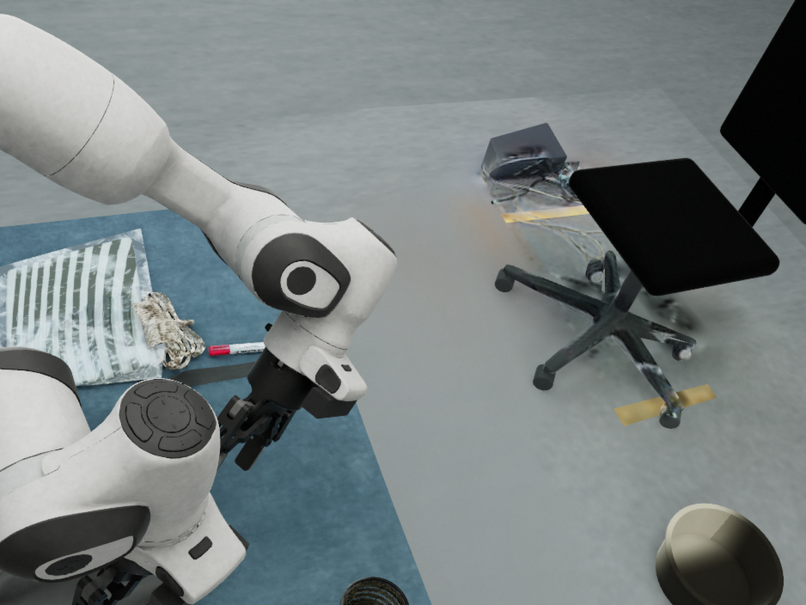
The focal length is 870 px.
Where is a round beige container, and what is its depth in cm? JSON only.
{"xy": [724, 555], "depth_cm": 224.3}
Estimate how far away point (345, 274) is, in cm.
94.3
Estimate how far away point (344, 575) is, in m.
1.191
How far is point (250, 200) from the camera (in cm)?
96.9
